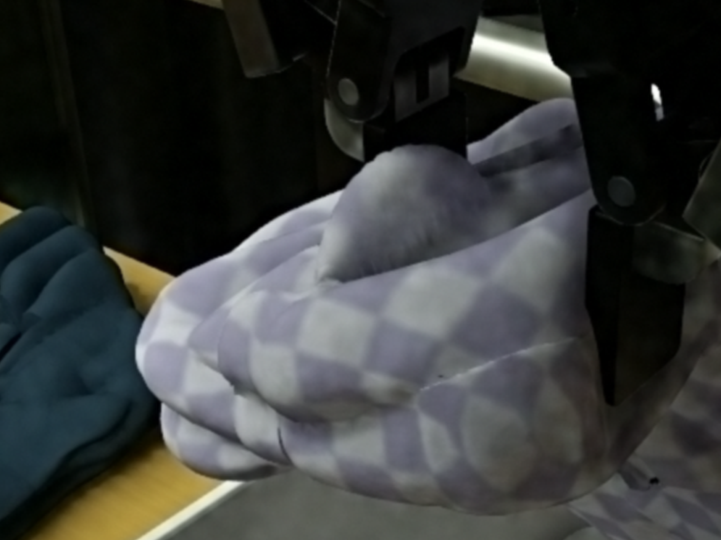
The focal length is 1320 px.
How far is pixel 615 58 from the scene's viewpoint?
0.183 meters

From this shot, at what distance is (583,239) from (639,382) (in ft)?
0.093

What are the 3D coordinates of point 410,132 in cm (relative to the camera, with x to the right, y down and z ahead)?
(0.9, -2.5, 23.5)

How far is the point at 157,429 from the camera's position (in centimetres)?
72.3

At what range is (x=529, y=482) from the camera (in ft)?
0.703

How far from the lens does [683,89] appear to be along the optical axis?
0.208 meters

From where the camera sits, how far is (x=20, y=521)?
2.137 ft

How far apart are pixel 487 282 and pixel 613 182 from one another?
0.096 feet

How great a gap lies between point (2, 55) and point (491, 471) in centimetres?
94.8

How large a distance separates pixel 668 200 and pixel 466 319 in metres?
0.038

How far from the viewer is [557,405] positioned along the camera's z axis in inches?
8.30

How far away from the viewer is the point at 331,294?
22.5cm

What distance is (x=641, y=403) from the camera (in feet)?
0.754

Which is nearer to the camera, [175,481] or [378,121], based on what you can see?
[378,121]

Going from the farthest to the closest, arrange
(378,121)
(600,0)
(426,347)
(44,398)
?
1. (44,398)
2. (378,121)
3. (426,347)
4. (600,0)

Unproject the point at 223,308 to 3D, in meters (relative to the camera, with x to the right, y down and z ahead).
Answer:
(-0.026, 0.007, 0.255)

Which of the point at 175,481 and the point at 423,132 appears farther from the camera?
the point at 175,481

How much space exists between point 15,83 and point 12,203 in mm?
108

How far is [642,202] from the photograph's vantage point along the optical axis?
194 millimetres

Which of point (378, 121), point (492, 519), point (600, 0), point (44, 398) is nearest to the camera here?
point (600, 0)

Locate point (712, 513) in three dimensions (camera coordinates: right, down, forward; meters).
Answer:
(0.085, 0.059, 0.317)

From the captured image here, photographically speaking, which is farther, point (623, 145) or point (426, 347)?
point (426, 347)

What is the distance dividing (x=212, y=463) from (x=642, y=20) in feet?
0.417
